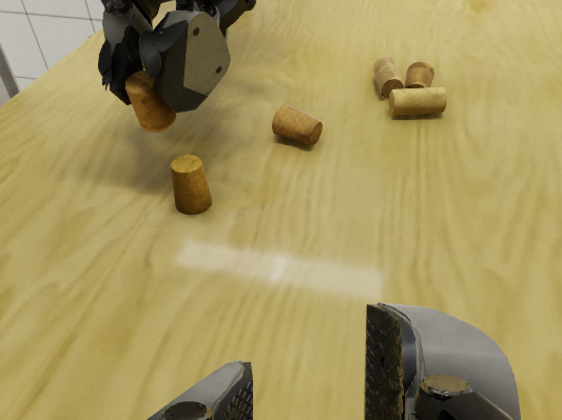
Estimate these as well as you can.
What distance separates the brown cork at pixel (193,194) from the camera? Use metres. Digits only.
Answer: 0.285
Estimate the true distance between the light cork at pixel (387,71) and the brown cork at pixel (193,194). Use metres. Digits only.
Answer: 0.200
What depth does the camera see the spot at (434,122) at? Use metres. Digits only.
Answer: 0.367
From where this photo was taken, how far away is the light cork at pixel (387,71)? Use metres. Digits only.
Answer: 0.392
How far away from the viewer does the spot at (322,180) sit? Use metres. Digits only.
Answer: 0.318
